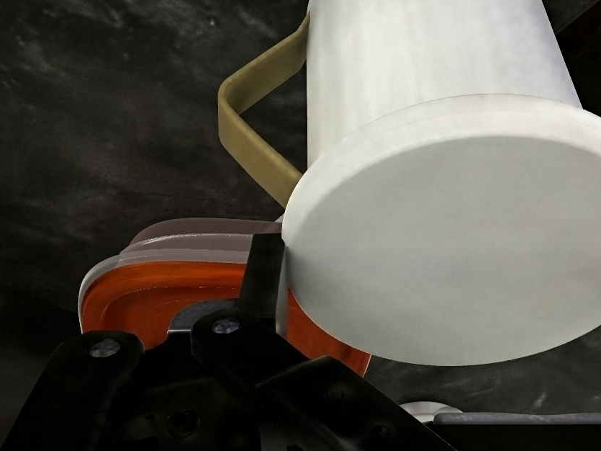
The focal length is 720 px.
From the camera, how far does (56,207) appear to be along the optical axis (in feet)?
1.29

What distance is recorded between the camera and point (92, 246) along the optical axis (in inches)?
16.38

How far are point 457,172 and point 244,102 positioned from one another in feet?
0.47

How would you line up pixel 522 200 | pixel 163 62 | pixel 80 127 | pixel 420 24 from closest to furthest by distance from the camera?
pixel 522 200 → pixel 420 24 → pixel 163 62 → pixel 80 127

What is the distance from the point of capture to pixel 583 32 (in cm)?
50.3

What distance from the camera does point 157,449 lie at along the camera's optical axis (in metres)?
0.12

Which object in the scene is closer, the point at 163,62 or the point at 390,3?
the point at 390,3

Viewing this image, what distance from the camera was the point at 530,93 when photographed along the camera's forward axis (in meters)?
0.20

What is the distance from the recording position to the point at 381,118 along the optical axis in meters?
0.14

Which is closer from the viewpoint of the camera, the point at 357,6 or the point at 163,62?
the point at 357,6

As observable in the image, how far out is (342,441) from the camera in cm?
8.4

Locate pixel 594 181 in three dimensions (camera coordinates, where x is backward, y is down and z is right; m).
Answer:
(-0.133, -0.008, 0.055)

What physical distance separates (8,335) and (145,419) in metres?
0.35

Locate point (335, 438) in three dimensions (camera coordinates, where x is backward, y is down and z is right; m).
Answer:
(-0.085, 0.025, 0.004)

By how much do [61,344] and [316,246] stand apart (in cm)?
5.6

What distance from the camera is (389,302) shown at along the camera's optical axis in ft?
0.54

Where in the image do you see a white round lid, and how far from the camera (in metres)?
(390, 223), 0.144 metres
